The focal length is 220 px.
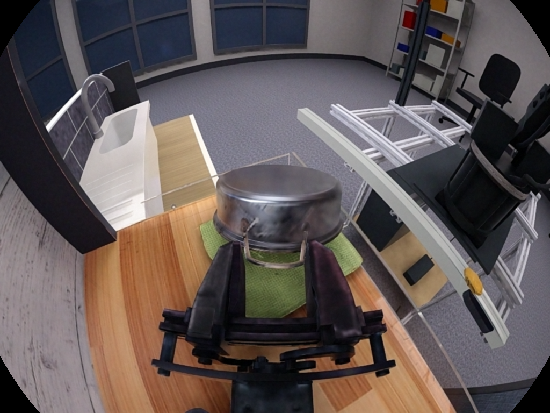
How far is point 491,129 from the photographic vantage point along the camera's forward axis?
0.418ft

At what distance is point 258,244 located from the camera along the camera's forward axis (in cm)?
11.7

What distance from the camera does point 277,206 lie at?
11.1cm

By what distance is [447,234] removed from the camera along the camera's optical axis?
0.883 metres

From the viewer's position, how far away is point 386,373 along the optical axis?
0.197 feet

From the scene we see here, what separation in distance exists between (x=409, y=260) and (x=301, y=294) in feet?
2.521

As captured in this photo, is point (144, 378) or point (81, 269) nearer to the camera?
point (144, 378)

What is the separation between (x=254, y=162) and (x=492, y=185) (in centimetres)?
112.1

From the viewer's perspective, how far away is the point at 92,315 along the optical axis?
12.2cm

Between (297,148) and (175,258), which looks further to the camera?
(297,148)

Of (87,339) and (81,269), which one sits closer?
(87,339)

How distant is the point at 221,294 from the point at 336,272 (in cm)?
5.0

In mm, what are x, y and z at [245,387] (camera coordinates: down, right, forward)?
(61, -10, 54)

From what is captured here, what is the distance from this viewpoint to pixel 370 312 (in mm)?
81

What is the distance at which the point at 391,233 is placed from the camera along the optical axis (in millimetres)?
644

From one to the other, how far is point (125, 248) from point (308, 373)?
18.9 centimetres

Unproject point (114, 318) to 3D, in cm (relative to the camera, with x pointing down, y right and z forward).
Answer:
(9.2, -13.2, 12.5)
